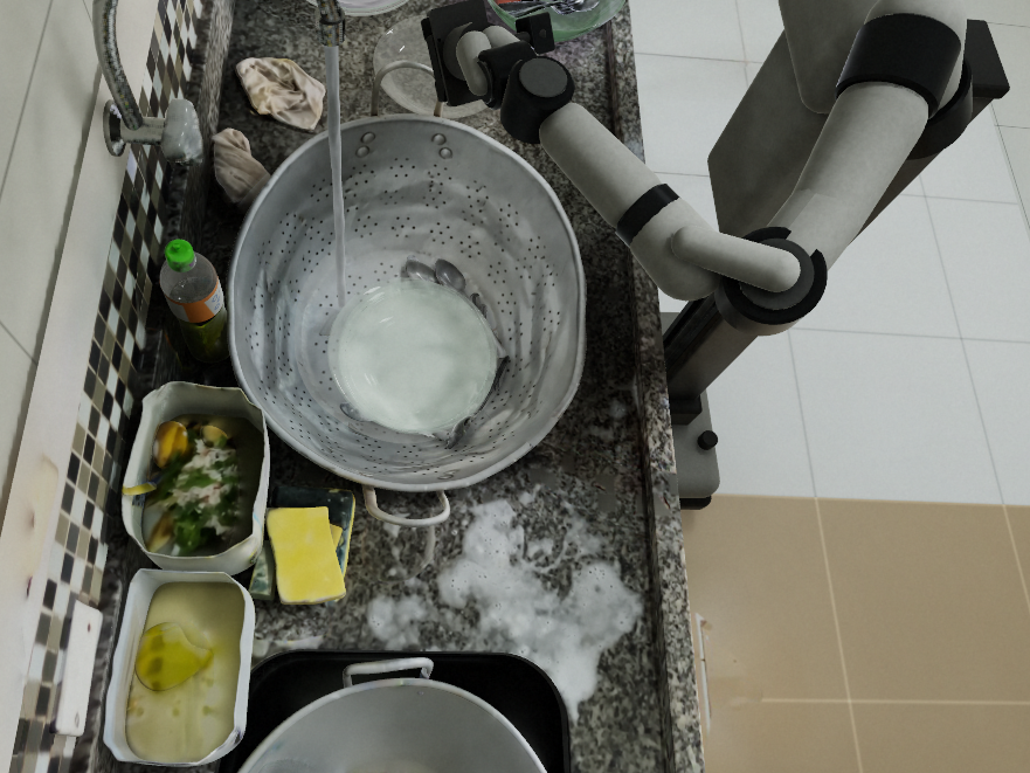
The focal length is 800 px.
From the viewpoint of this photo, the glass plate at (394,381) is 1120 millimeters away.
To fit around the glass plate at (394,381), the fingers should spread 223 millimeters.
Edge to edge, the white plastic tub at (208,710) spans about 134 millimeters.
